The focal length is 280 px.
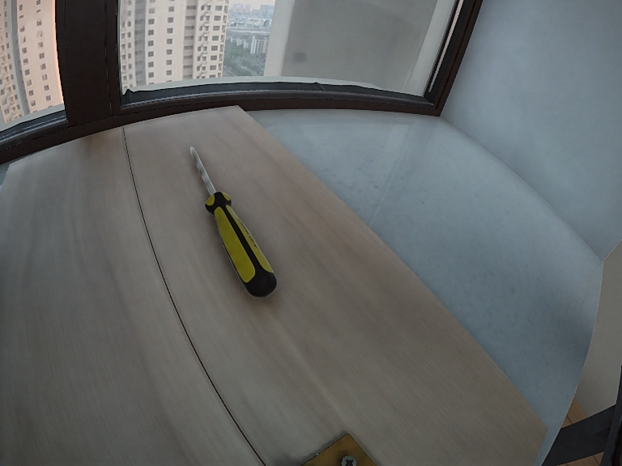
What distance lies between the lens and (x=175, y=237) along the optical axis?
0.603 ft

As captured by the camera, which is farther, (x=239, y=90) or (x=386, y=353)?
(x=239, y=90)

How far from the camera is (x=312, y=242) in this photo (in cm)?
20.8

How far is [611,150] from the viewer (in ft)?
0.968

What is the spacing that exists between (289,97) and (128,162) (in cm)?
28.0

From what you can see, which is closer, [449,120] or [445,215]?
[445,215]

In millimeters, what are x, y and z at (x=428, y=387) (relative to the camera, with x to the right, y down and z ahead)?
(71, 94, 141)

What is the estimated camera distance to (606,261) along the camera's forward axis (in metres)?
0.701

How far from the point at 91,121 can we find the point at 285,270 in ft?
1.125

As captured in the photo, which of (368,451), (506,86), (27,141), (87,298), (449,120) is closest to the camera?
(368,451)

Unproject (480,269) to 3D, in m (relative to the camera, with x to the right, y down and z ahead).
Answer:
(0.177, 0.038, 0.252)

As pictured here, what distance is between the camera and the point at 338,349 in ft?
0.499

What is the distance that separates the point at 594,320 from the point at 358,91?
572 millimetres

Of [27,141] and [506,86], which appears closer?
[27,141]

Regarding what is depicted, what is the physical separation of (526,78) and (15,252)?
2.740ft

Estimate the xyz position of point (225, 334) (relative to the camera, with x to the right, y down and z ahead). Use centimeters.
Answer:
(-4.8, 5.7, 14.4)

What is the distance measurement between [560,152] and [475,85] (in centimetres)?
26.1

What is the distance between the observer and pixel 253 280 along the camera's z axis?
0.512 ft

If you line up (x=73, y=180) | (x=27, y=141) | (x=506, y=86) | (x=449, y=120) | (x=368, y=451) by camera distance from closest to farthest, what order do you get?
(x=368, y=451), (x=73, y=180), (x=27, y=141), (x=506, y=86), (x=449, y=120)

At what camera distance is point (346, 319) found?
16.7 centimetres

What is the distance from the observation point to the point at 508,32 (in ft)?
1.311

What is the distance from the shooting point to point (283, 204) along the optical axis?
0.232m

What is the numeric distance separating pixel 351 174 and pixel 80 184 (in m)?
0.295
